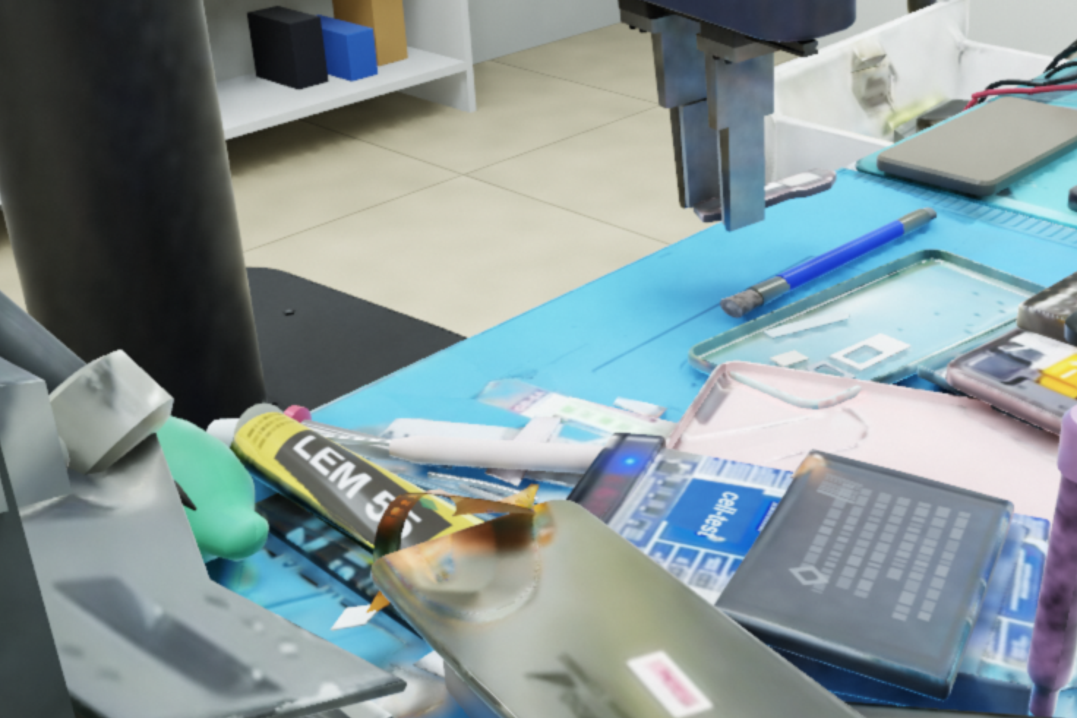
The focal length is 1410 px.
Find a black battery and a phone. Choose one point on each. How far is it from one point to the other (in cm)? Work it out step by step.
Black battery: pixel (894, 554), depth ≈ 41.2 cm
Phone: pixel (998, 160), depth ≈ 75.5 cm
Offset in the image plane ≈ 18.9 cm
Depth offset = 75.5 - 41.2 = 34.3 cm
Distance = sqrt(offset in the image plane^2 + depth offset^2) = sqrt(18.9^2 + 34.3^2) = 39.2 cm
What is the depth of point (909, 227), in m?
0.69
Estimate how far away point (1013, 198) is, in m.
0.73
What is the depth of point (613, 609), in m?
0.38
